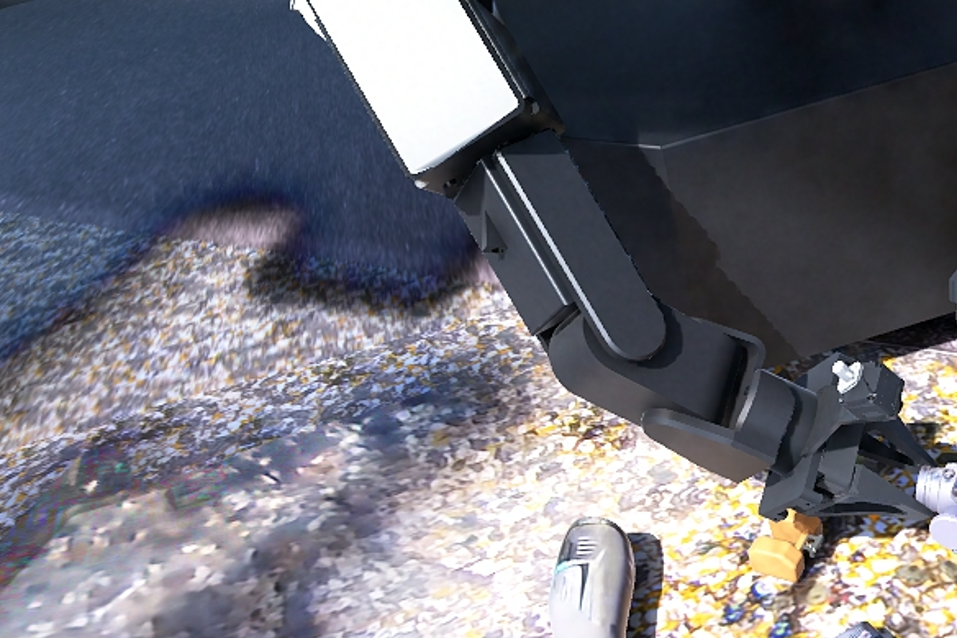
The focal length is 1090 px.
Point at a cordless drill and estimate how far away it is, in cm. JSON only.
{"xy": [584, 599], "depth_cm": 69.1}
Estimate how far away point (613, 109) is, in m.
0.797
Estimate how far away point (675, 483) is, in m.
0.834
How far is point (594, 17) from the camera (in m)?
0.970
